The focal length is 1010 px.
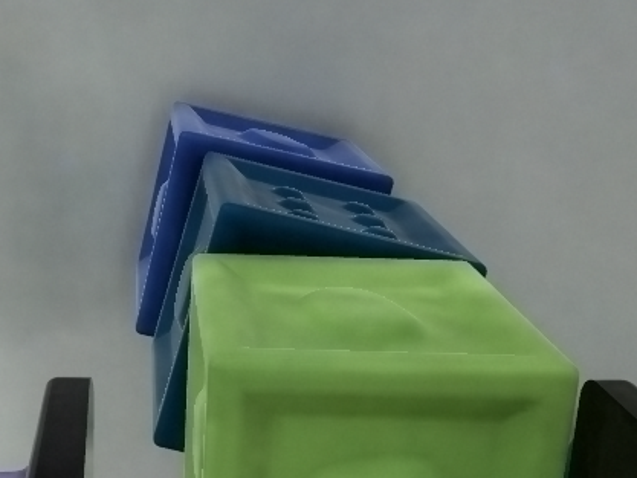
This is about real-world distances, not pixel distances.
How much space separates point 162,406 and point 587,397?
0.08 meters

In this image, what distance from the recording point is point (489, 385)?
15.1 centimetres

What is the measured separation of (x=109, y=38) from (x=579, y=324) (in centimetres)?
16.9

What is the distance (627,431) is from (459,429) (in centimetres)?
2.3

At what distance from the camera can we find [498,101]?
309 millimetres

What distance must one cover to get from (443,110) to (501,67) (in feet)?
0.07

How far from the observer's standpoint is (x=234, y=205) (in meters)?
0.19

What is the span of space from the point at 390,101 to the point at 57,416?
0.612ft

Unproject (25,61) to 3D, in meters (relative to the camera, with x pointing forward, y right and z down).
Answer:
(0.282, -0.084, -0.051)

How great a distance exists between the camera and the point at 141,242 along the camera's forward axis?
0.30 meters

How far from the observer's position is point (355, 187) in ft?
0.82

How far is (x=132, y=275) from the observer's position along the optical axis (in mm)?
305

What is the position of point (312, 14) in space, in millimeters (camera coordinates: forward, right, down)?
(293, -2, -63)

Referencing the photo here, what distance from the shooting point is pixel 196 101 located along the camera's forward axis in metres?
0.29

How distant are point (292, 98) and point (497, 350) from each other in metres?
0.15

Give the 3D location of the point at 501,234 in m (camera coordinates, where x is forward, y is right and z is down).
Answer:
(0.320, 0.054, -0.001)

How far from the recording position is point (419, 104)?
30.5 cm

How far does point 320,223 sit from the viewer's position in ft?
0.65
